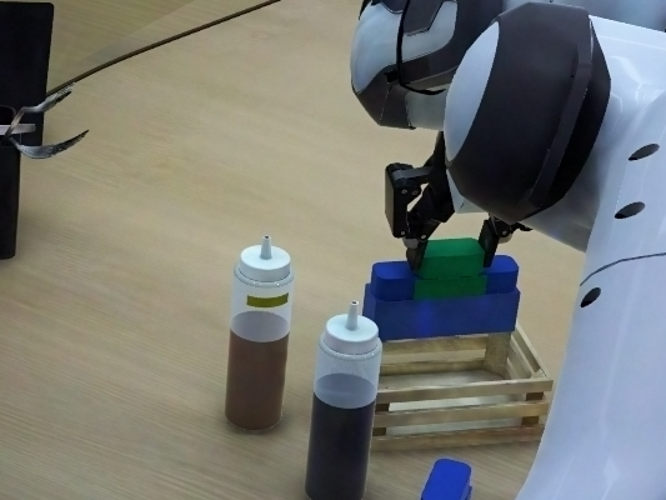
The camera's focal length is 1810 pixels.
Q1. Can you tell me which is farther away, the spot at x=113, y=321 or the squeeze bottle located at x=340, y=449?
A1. spot at x=113, y=321

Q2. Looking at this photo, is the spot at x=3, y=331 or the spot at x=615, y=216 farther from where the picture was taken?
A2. spot at x=3, y=331

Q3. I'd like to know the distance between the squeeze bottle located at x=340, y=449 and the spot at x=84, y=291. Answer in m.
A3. 0.39

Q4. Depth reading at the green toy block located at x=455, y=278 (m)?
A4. 1.48

